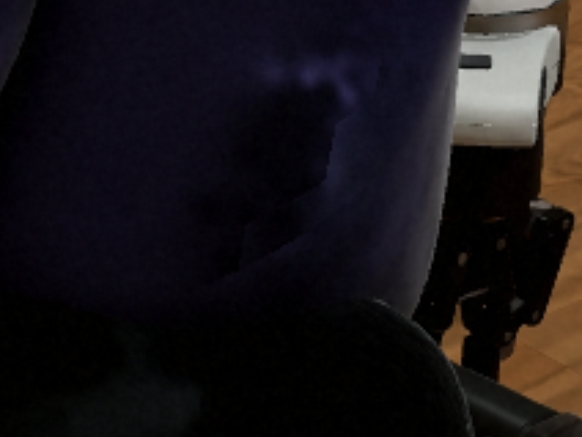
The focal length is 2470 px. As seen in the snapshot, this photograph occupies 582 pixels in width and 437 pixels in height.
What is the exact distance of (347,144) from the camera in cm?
42.6

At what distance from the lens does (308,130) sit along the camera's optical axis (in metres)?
0.42

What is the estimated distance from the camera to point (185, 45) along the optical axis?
1.386 ft

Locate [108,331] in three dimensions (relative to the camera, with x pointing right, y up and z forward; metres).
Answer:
(-0.031, -0.019, 0.416)

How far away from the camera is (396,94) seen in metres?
0.43

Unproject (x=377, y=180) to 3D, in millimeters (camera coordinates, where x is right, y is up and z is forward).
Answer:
(15, 7, 434)

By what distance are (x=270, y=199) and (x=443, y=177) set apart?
0.202 feet

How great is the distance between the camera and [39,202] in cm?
42.0

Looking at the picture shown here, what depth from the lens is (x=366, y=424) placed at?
42.5 centimetres

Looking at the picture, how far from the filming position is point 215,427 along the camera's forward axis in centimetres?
41.9

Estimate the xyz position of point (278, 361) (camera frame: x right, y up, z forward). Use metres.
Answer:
(-0.002, -0.025, 0.428)

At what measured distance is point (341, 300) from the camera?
1.458 ft

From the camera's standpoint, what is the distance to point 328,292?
0.44 metres
